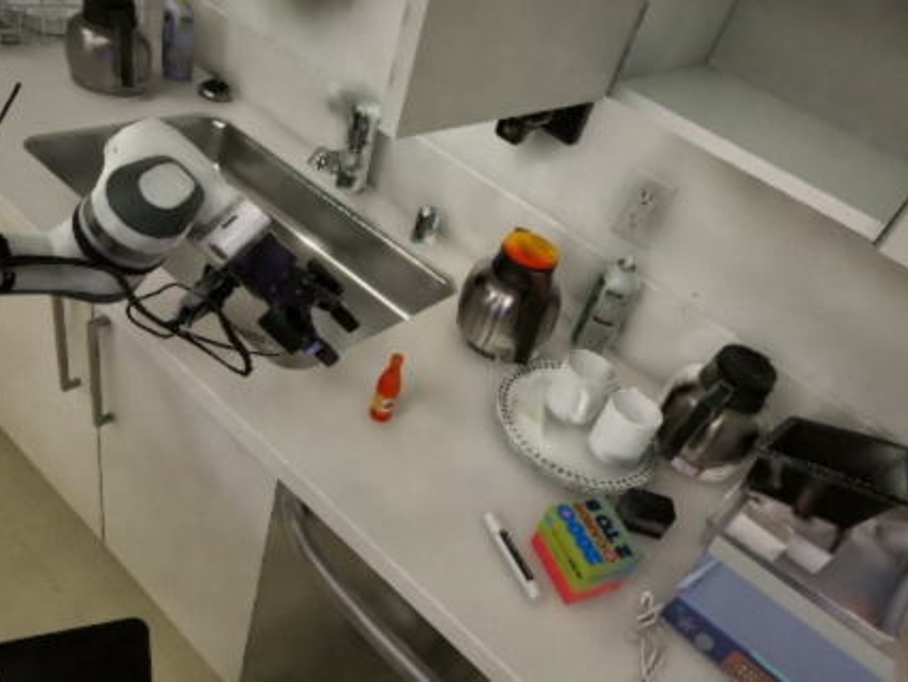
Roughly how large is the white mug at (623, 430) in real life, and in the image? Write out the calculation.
Actual size ≈ 11.5 cm
Endpoints: (605, 464), (644, 394)
Size in pixels = √((644 - 605)² + (464 - 394)²) = 80 px
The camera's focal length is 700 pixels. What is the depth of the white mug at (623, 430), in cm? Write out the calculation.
Distance = focal length · actual size / size in pixels = 700 · 11.5 / 80 = 100.6 cm
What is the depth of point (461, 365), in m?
1.111
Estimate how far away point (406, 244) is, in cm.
134.4
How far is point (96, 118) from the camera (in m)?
1.356
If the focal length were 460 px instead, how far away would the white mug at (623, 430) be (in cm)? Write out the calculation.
Distance = focal length · actual size / size in pixels = 460 · 11.5 / 80 = 66.1 cm
